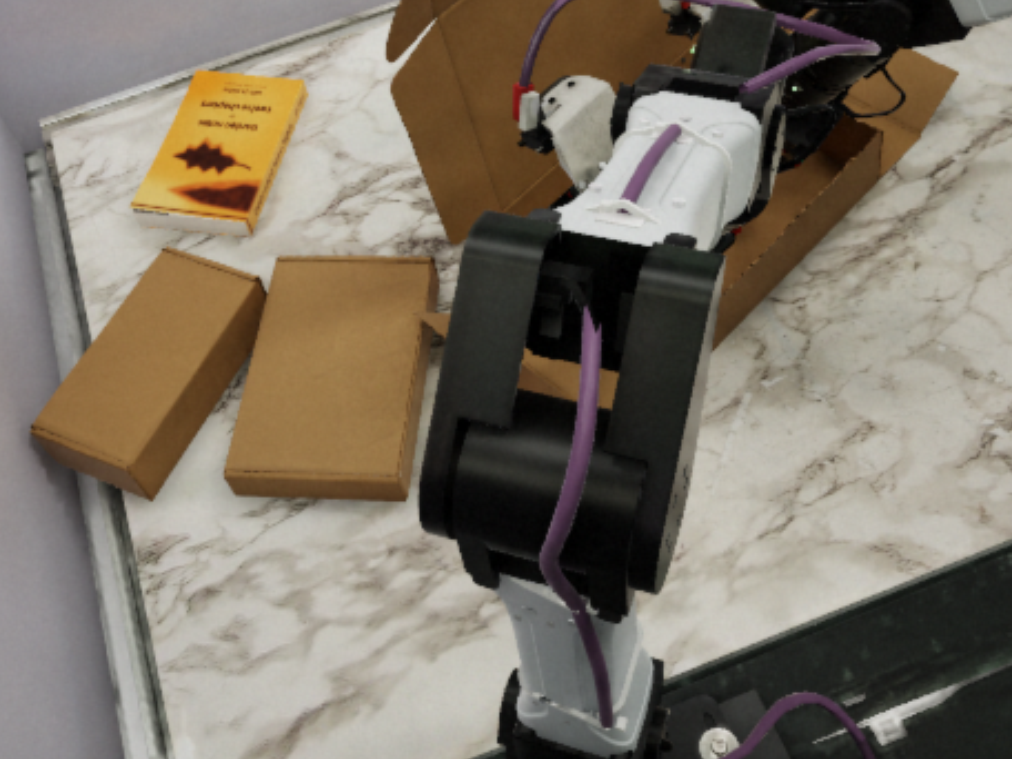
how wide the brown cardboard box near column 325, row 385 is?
13.6 cm
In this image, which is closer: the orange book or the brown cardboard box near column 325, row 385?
The brown cardboard box
